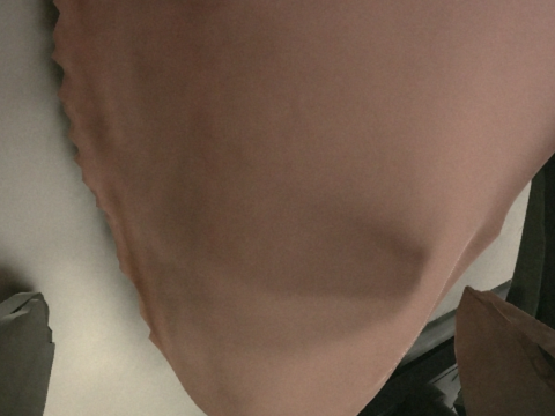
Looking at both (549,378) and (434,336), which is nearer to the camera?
(549,378)

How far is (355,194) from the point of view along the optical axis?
122 millimetres

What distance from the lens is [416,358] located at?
41.6cm

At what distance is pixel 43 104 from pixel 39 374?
0.155 ft

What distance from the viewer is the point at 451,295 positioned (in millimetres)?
366

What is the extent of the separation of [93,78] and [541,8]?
0.226 ft

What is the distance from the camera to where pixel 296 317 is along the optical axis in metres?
0.14

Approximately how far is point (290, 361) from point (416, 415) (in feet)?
0.80

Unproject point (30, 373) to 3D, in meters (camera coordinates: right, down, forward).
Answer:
(-0.040, 0.027, 0.134)

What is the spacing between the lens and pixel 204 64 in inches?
3.75

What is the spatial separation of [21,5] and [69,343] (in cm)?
7.7

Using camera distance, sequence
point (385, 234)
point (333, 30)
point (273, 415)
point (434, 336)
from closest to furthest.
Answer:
point (333, 30)
point (385, 234)
point (273, 415)
point (434, 336)

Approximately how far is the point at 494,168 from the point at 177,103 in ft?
0.26

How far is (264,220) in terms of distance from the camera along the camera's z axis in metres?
0.12

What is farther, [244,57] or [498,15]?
[498,15]

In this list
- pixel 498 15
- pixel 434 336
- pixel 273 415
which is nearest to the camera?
pixel 498 15

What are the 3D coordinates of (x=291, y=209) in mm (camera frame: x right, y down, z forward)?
(2, 0, 117)

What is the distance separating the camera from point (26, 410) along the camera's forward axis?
0.432 ft

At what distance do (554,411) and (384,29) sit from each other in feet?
0.17

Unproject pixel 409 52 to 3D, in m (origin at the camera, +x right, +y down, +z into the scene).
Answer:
(0.016, -0.019, 0.103)

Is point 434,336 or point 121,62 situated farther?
point 434,336

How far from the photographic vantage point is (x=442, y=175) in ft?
0.45

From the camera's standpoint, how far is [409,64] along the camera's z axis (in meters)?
0.10
